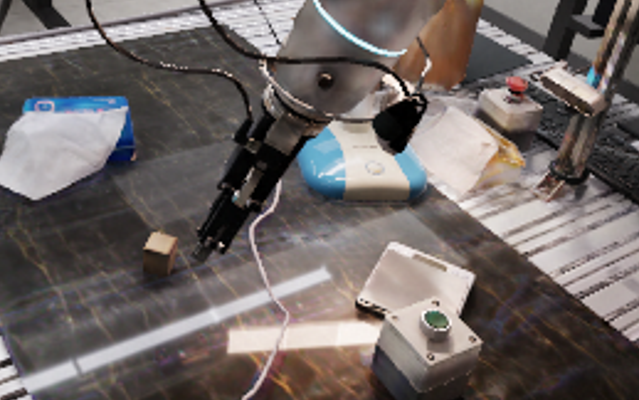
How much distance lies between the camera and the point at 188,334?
0.823 metres

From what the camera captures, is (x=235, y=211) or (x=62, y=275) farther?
(x=62, y=275)

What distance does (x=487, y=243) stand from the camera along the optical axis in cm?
103.6

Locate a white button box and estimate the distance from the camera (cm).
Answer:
(420,379), 76.4 cm

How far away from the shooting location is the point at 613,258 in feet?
3.472

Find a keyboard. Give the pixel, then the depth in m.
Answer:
[622, 166], 1.206 m

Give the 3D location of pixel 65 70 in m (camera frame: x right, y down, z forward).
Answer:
(-0.397, -0.202, 1.204)

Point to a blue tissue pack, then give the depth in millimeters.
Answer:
(55, 141), 977 millimeters

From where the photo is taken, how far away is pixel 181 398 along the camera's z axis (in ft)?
2.491

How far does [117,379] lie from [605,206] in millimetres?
725

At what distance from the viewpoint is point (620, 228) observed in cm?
111.5

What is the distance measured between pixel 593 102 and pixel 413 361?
0.434 meters

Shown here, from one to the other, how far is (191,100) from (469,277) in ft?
1.643

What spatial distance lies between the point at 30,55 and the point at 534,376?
34.31 inches

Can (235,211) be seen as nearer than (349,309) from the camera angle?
Yes

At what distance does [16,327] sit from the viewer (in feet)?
2.578

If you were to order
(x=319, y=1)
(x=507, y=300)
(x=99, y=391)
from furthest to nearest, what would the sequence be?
(x=507, y=300) > (x=99, y=391) > (x=319, y=1)

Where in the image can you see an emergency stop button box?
[516,107]

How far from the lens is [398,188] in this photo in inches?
41.78

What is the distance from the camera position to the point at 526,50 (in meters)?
1.547

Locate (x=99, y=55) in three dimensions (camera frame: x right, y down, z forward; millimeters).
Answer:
(-358, -235, 1260)
